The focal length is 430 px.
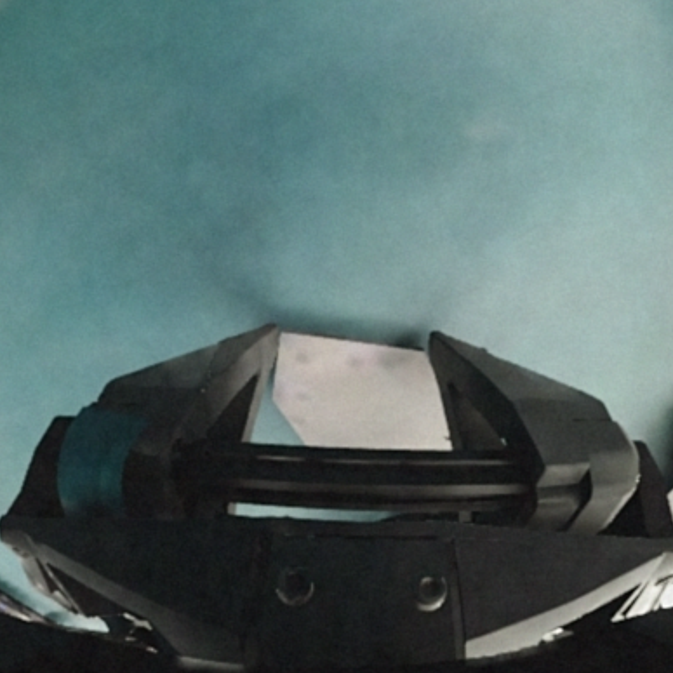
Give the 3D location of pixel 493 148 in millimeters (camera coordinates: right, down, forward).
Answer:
(51, -63, 128)

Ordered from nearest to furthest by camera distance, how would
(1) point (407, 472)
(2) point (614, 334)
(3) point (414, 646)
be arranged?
1. (3) point (414, 646)
2. (1) point (407, 472)
3. (2) point (614, 334)

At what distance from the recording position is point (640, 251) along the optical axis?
0.468 feet

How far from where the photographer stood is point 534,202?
0.137 metres

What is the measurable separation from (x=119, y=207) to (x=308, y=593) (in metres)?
0.148

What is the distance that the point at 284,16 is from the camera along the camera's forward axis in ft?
0.350

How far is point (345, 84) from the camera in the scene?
0.119m

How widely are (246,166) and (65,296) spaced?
0.101 meters

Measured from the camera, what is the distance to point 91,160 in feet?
0.432

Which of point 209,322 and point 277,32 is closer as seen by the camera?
point 277,32

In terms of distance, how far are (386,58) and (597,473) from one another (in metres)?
0.125

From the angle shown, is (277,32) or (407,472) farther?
(277,32)

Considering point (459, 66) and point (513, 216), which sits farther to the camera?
point (513, 216)

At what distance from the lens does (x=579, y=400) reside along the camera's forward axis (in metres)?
0.090

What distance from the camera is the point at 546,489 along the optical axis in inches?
3.05

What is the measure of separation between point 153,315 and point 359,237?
9.0 centimetres

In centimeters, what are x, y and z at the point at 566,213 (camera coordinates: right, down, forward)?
(8.3, -4.6, 13.8)

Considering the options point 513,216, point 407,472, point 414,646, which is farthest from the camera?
point 513,216

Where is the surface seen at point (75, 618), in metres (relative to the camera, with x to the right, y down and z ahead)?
(-0.402, 0.422, 0.477)

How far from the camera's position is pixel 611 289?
6.04 inches

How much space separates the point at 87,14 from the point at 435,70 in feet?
0.382

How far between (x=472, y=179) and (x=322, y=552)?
0.408 feet

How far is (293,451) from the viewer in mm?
89
